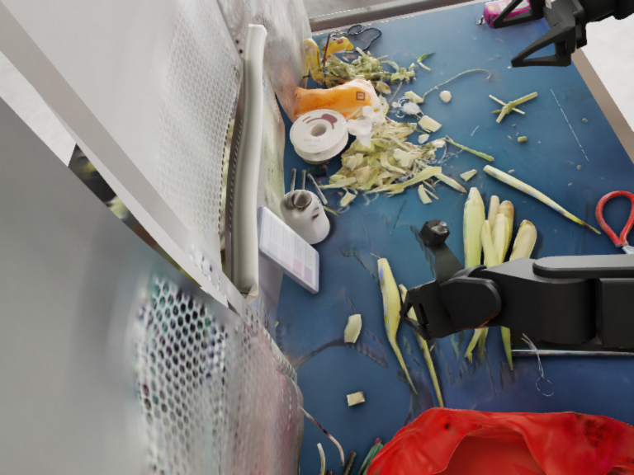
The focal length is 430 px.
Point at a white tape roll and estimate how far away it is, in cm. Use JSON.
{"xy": [330, 128], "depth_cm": 82.5}
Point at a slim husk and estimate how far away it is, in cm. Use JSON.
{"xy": [437, 388], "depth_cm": 59.4}
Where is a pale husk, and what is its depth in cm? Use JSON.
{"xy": [498, 174], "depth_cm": 75.0}
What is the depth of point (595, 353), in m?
0.576
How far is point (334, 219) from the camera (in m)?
0.781
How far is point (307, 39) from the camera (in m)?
0.976
